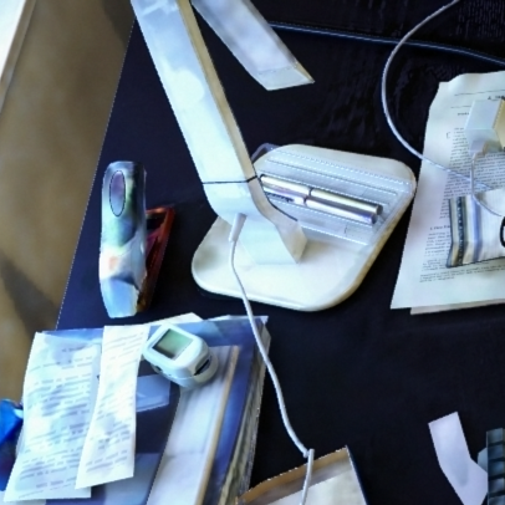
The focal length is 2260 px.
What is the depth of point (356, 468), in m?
1.813
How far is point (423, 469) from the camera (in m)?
1.790
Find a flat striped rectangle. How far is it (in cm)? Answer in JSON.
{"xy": [477, 231], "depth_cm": 192.1}
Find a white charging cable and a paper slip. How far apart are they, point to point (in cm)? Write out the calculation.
White charging cable: pixel (480, 148), depth ~ 196.9 cm
Paper slip: pixel (467, 477), depth ~ 176.3 cm
Difference across the image ~ 27.4 cm
Depth difference = 196.9 - 176.3 = 20.6 cm
Distance = sqrt(difference across the image**2 + depth difference**2) = sqrt(27.4**2 + 20.6**2) = 34.3 cm
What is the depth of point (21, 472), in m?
1.877
